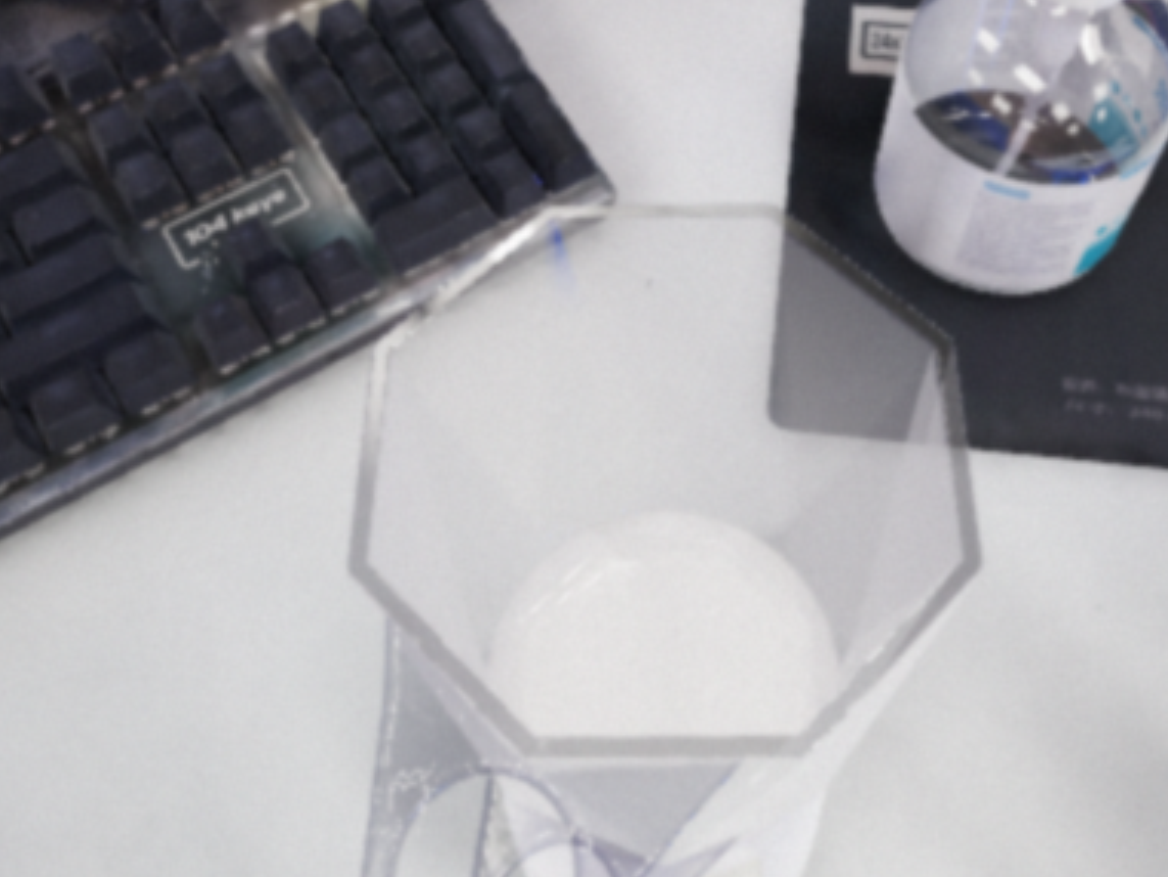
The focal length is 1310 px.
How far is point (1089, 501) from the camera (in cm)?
40.8
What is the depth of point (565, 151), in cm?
42.4
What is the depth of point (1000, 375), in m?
0.427
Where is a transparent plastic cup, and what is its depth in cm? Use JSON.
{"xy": [620, 559], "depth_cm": 26.4}
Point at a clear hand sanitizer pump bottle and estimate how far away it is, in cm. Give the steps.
Position in the image: (1019, 160)
Endpoints: (895, 79), (1155, 159)
Size in pixels = √((1155 − 895)² + (159 − 79)²) = 272 px
Actual size ≈ 8.1 cm
Depth = focal length × actual size / size in pixels = 1310 × 8.1 / 272 = 39.0 cm
